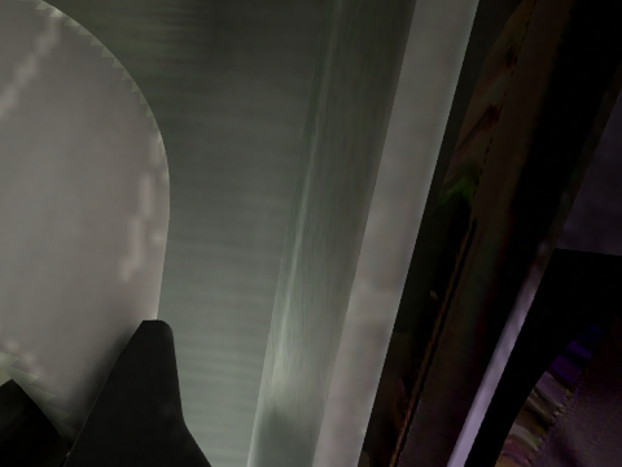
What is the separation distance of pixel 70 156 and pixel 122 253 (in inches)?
0.57

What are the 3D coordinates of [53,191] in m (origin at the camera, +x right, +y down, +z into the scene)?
(-0.031, -0.005, 0.095)

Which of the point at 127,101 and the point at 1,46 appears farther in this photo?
the point at 127,101

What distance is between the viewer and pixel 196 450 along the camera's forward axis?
6.0 centimetres

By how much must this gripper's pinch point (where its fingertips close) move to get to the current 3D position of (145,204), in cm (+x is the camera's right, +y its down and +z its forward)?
(-0.2, -2.2, 2.1)

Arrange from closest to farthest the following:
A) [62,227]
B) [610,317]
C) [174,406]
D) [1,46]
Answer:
1. [174,406]
2. [62,227]
3. [1,46]
4. [610,317]

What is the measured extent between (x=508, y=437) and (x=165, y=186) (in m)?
0.360

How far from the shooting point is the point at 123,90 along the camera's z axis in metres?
0.139

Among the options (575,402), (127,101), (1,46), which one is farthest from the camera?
(575,402)

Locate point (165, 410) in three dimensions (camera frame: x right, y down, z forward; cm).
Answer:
(-1.2, 1.5, 6.8)

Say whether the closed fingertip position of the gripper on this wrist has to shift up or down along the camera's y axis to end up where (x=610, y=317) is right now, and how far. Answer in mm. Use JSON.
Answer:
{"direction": "down", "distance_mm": 41}

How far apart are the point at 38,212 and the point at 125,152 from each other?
0.036 metres

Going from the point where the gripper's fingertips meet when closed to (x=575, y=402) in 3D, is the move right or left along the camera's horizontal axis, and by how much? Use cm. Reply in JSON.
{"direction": "right", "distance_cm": 18.7}

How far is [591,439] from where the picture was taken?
1.565 ft

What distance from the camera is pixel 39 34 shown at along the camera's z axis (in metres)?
0.126

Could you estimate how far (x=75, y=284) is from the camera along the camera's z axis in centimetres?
8.8

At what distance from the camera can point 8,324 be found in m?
0.073

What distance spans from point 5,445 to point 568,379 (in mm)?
489

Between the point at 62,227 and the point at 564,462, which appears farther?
the point at 564,462

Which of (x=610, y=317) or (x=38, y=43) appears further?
(x=610, y=317)

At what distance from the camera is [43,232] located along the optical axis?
0.088 m

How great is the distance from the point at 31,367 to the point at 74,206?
0.095 feet

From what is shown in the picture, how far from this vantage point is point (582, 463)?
0.461 meters

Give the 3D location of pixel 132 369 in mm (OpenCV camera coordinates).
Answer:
(-18, 13, 79)

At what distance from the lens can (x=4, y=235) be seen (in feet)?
0.267

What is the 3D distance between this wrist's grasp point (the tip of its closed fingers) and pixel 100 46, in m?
0.066
